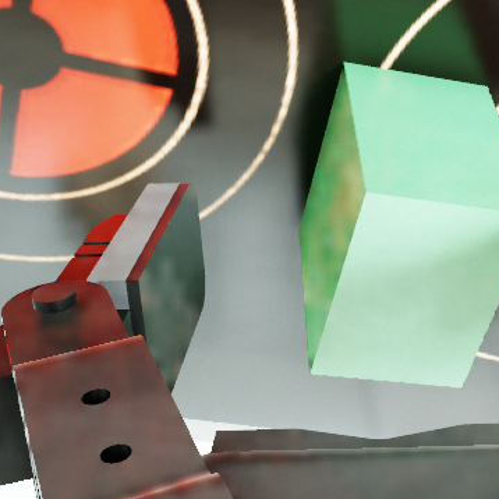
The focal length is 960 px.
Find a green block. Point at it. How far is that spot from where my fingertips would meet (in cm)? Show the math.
Where the fingertips would meet: pixel (380, 238), depth ~ 15.5 cm
Green block: pixel (414, 300), depth ~ 14.9 cm
Forward = object depth - fingertip depth = 14.9 - 15.5 = -0.6 cm
Right of the fingertips ~ 0.5 cm
Down from the fingertips ~ 0.9 cm
Straight-line distance = sqrt(forward**2 + right**2 + down**2) = sqrt((-0.6)**2 + 0.5**2 + 0.9**2) = 1.2 cm
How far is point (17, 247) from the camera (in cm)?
18.2
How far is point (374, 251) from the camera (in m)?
0.143
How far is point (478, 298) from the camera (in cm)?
15.1
